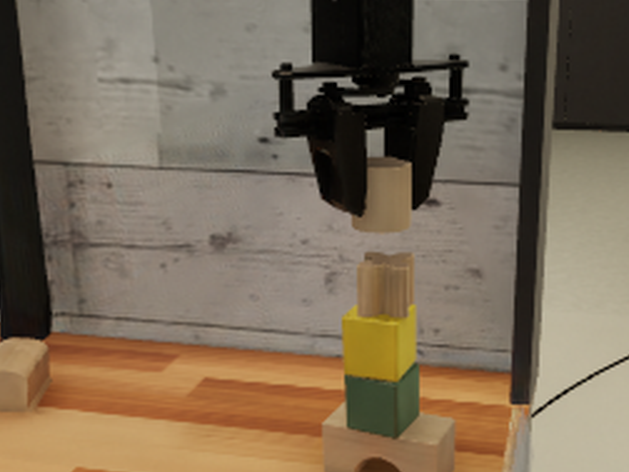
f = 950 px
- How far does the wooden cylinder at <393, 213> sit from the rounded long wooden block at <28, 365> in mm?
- 258 mm.
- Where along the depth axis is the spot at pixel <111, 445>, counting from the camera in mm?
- 516 mm.
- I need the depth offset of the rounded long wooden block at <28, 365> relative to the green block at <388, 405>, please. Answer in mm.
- 120 mm.
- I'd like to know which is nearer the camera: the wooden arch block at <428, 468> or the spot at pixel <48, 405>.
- The wooden arch block at <428, 468>.
